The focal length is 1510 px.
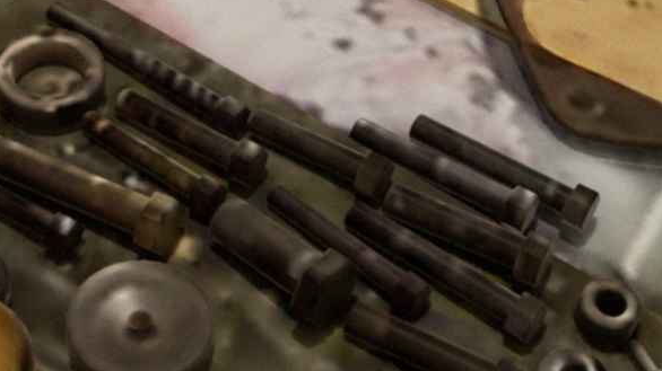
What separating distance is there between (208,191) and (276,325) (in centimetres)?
3.1

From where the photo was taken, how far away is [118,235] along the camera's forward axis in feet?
0.99

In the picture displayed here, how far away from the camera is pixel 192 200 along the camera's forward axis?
305 millimetres

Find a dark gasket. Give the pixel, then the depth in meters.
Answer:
(624, 120), 0.332 meters

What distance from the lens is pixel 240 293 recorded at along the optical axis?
0.30 m

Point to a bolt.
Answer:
(332, 286)

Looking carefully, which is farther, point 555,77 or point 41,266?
point 555,77

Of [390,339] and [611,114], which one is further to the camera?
[611,114]

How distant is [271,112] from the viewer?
0.33m

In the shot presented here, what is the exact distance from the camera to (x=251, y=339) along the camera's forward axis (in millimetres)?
291

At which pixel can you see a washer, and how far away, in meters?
(606, 326), 0.293 meters

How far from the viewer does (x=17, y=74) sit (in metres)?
0.33

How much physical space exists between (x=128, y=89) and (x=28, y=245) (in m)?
0.04

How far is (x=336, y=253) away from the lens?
288mm

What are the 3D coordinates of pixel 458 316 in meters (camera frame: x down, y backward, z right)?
(0.026, -0.299, 0.025)

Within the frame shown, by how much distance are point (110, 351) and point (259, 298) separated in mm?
33

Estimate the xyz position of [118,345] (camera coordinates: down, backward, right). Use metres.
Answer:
(0.030, -0.280, -0.040)

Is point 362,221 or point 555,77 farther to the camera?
point 555,77

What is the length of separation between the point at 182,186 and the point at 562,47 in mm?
97

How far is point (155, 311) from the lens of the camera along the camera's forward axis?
285mm
